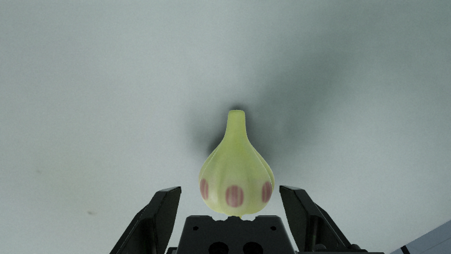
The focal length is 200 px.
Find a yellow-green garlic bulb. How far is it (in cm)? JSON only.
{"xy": [244, 177], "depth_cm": 13.3}
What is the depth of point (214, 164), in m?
0.142
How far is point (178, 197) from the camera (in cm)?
14.4
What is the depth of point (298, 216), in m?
0.113
